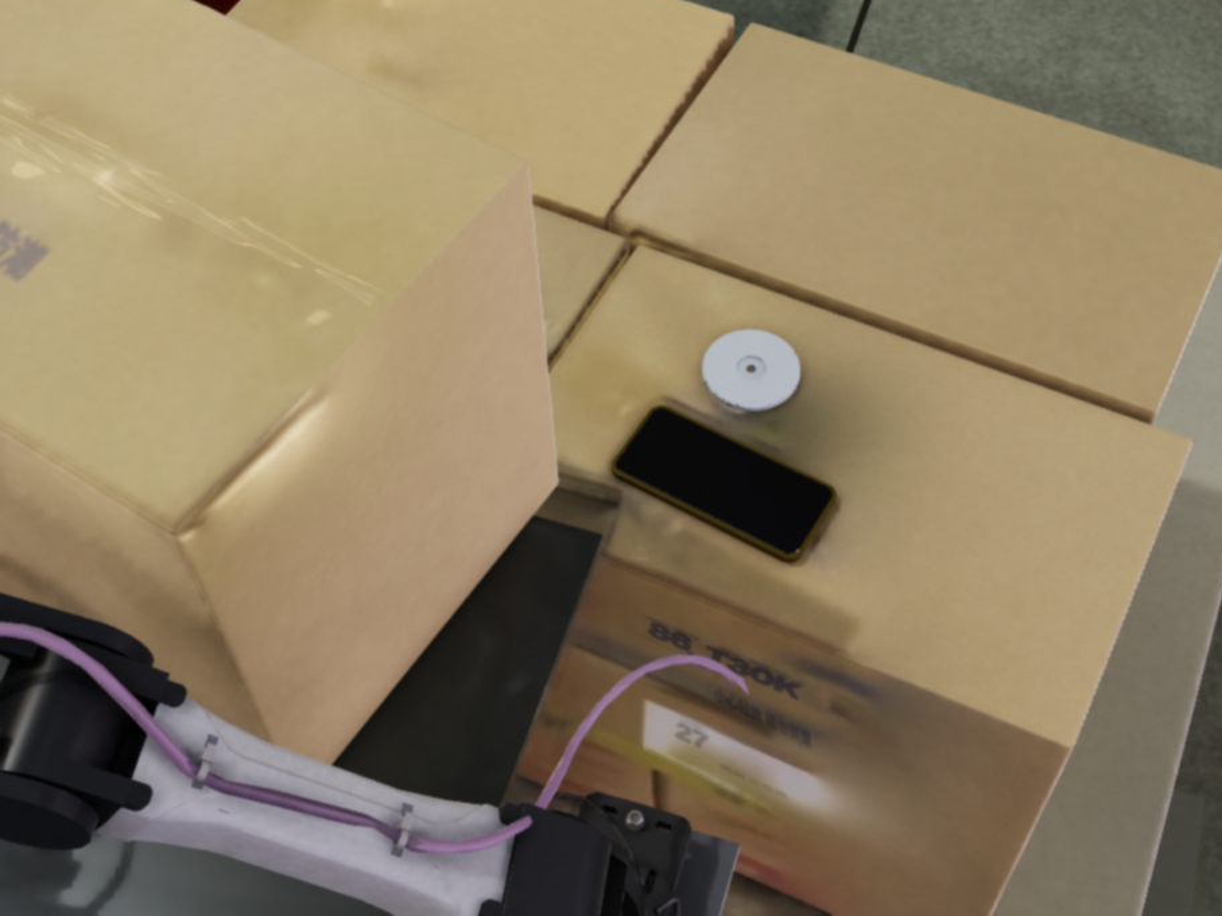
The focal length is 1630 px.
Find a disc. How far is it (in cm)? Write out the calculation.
Position in the image: (782, 372)
Opposite edges: (701, 370), (800, 370)
Apparent size = 800 − 701 = 99 px
True size ≈ 8.0 cm
Depth = focal length × true size ÷ apparent size = 1630 × 8.0 ÷ 99 = 131.7 cm
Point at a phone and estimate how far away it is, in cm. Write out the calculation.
Position in the image: (741, 501)
Opposite edges: (630, 435), (818, 529)
Apparent size = √((818 − 630)² + (529 − 435)²) = 210 px
True size ≈ 16.7 cm
Depth = focal length × true size ÷ apparent size = 1630 × 16.7 ÷ 210 = 129.6 cm
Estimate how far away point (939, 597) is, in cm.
120.6
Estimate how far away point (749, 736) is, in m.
1.353
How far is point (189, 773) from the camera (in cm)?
75.6
